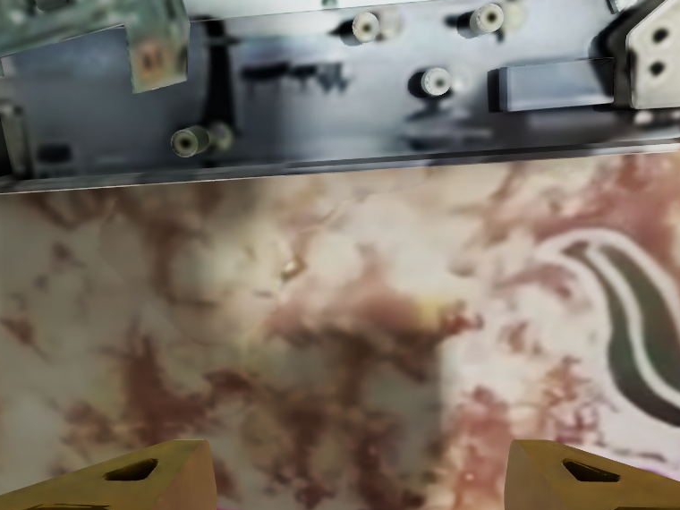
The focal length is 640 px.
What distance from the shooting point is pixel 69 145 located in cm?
12.1

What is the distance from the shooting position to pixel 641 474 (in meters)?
0.08

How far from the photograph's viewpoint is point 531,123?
0.12 m

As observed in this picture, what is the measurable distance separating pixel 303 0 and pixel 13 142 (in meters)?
0.06

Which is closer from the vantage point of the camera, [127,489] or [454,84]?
[127,489]

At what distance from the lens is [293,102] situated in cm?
11.7

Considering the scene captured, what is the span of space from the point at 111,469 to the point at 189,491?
10 mm

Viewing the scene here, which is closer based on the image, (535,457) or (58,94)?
(535,457)

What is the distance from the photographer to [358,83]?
0.380ft

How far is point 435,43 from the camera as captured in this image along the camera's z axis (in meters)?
0.11

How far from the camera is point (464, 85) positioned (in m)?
0.12

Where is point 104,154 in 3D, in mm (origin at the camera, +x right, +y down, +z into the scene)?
(-44, -19, 121)

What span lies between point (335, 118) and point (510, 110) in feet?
0.10

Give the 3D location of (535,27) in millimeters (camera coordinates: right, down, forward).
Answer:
(34, -40, 112)

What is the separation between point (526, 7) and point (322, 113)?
0.04 meters

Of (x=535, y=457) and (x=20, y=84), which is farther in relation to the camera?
(x=20, y=84)

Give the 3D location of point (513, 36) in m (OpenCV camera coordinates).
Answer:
(0.030, -0.038, 0.113)

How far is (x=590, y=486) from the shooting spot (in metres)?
0.07

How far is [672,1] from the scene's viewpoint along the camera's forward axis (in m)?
0.10

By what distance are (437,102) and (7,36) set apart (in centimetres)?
7.2
